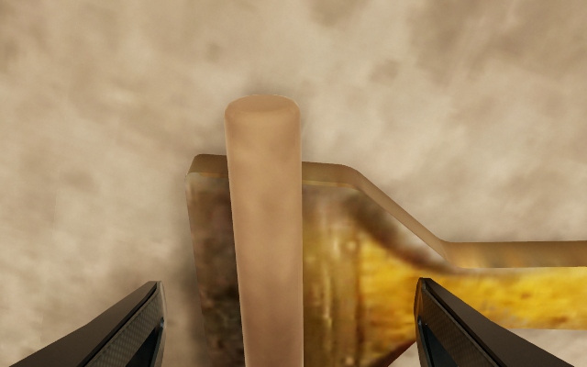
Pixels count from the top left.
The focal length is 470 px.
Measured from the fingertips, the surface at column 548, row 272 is 8 cm away.
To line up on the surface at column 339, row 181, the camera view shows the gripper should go up.
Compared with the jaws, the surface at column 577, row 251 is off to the right.
